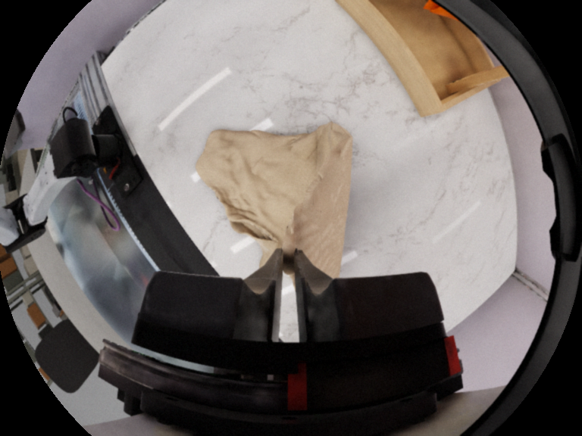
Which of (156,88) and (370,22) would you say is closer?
(370,22)

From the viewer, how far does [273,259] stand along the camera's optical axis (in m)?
0.12

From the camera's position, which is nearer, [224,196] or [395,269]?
[224,196]

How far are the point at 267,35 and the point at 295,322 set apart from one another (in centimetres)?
53.4

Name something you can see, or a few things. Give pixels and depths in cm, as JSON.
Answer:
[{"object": "crumpled beige cloth", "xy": [255, 191], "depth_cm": 30.2}]

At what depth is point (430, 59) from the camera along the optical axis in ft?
0.74

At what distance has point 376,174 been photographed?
29.8 cm

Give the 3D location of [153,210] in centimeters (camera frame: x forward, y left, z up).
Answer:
(31.6, 25.3, 1.3)

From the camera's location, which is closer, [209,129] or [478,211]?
[209,129]

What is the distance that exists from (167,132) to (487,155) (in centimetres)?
63.2

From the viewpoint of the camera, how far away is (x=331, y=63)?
0.25 metres

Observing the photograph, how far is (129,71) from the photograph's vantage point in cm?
23.9

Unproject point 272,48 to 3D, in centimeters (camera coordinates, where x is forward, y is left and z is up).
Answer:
(24.2, 2.9, 26.8)

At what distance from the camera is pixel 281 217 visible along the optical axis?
0.31 meters

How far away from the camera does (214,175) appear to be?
295 millimetres

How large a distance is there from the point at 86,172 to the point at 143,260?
0.731 feet

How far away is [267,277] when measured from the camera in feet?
0.29

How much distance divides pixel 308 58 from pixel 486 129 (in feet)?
1.29
